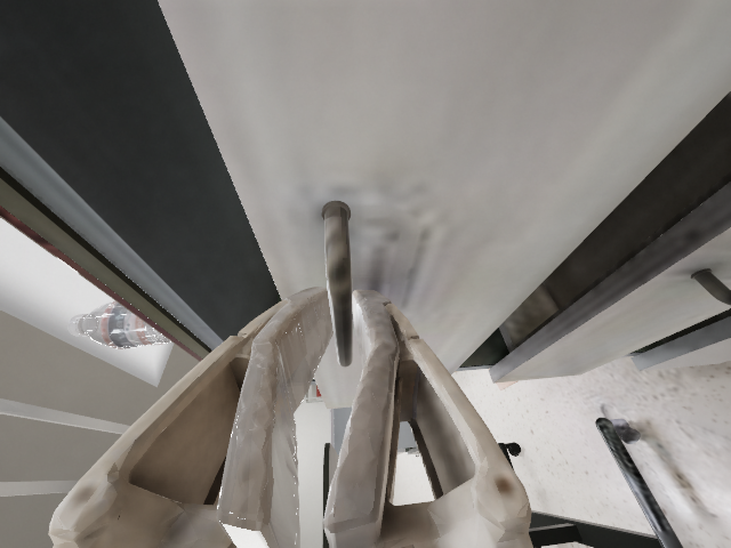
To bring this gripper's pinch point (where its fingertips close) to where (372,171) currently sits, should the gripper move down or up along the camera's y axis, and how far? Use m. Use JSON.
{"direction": "up", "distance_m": 0.046}

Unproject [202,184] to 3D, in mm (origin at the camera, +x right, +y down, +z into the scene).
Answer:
(-138, -76, 223)

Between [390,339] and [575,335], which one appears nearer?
[390,339]

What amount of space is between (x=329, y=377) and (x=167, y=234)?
17.5 centimetres

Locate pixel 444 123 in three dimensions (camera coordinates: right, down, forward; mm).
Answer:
(22, -42, 73)

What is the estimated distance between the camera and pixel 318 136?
0.073 meters

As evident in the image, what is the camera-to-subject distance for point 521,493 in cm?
4.3

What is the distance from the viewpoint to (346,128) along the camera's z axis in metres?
0.072

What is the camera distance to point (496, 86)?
0.219 feet

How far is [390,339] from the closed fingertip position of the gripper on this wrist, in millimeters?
46

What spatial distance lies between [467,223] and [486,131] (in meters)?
0.036

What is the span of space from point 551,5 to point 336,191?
0.214 ft

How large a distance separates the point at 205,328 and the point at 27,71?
0.174 metres

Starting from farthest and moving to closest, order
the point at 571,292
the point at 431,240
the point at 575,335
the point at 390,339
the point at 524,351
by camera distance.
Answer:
the point at 571,292
the point at 524,351
the point at 575,335
the point at 431,240
the point at 390,339

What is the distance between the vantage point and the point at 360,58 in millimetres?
60

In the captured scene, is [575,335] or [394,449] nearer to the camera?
[394,449]

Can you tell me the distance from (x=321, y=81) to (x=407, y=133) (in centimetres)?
2.6

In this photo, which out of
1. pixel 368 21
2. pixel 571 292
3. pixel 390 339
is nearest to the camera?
pixel 368 21

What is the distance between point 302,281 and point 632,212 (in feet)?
1.247

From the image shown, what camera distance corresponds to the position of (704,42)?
0.064m

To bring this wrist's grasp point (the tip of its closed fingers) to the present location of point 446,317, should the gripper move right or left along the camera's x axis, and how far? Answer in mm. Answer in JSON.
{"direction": "right", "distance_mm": 62}

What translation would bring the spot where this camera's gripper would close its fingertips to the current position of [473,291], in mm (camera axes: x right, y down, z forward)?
(70, -4, 24)

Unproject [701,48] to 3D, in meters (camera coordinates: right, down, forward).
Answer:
(0.082, -0.055, 0.064)

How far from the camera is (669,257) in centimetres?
17.1

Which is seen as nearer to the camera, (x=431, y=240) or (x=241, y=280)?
(x=431, y=240)

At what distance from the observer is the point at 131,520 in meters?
0.044

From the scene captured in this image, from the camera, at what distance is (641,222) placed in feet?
0.947
